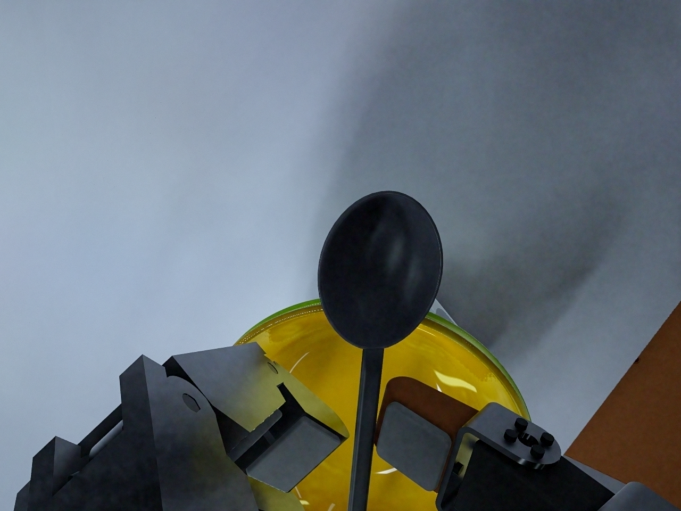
<question>Depth of the point at (163, 384) from the viewer?</question>
<answer>105 millimeters.</answer>
<question>Tell me how far into the scene the black spoon seen at (364, 294) sits, measured from the camera.</question>
<answer>185 millimeters.</answer>
<question>Report the depth value at the point at (141, 506).</question>
<answer>80 millimeters.</answer>
